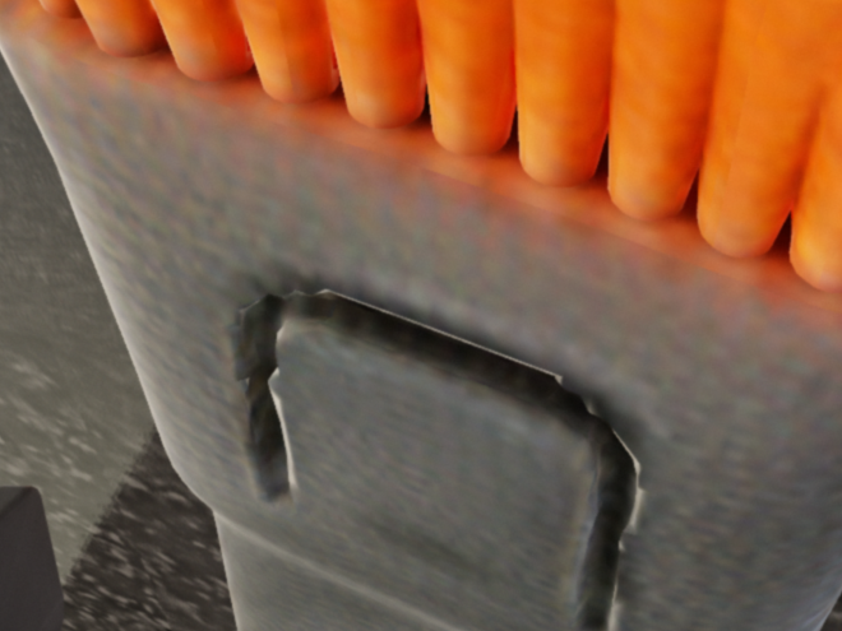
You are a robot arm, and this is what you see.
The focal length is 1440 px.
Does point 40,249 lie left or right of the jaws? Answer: It's left for point 40,249.
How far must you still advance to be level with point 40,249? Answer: About 15.2 cm, forward only.
